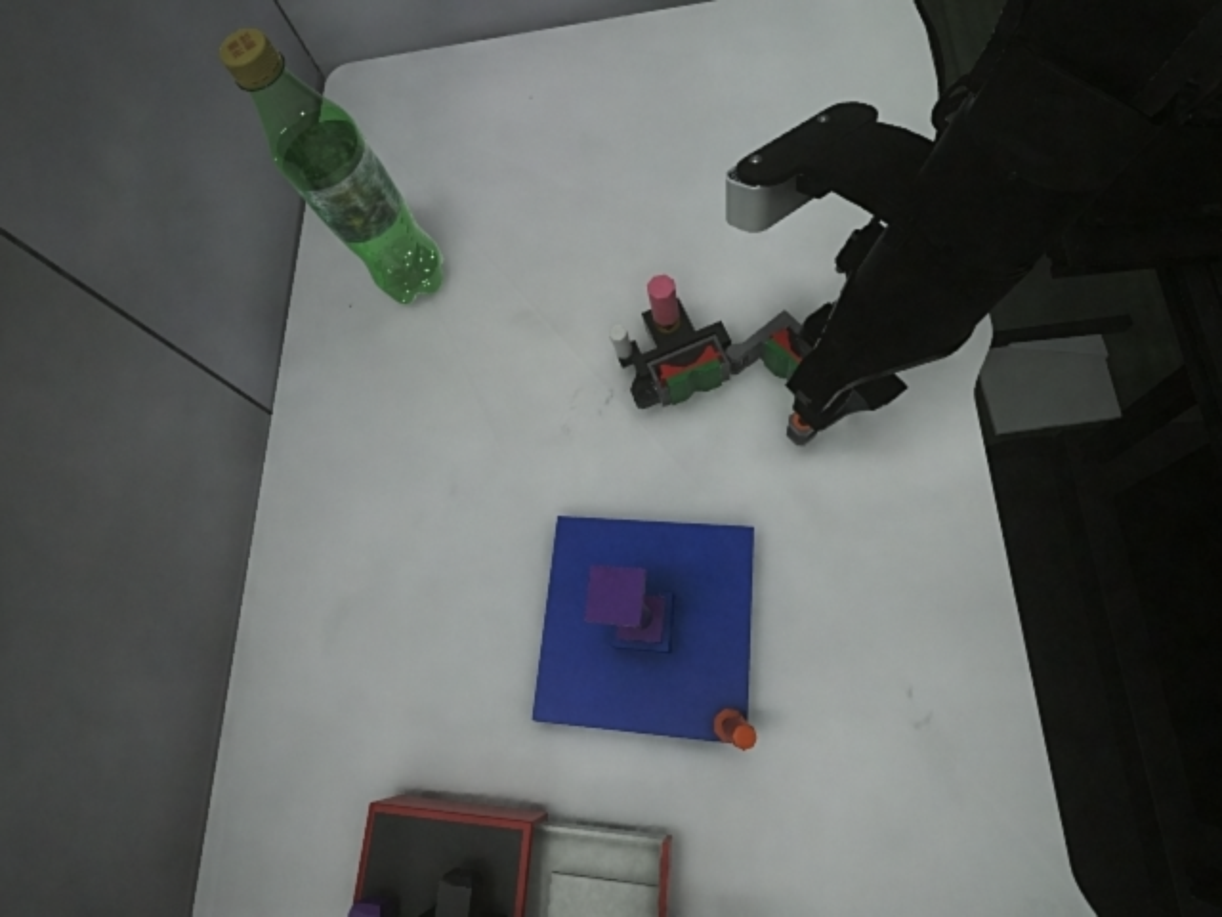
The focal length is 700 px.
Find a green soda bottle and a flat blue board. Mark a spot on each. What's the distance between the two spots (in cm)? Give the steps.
Green soda bottle: pixel (363, 191), depth ≈ 50.3 cm
Flat blue board: pixel (715, 639), depth ≈ 48.1 cm
Offset across the image ≈ 40.1 cm
Depth offset = 50.3 − 48.1 = 2.2 cm
Straight-line distance = √(offset across the image² + depth offset²) = √(40.1² + 2.2²) = 40.2 cm
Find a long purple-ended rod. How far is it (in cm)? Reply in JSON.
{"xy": [604, 597], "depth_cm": 37.3}
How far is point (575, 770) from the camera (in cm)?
48.0
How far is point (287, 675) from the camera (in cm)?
53.8
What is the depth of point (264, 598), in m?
0.562
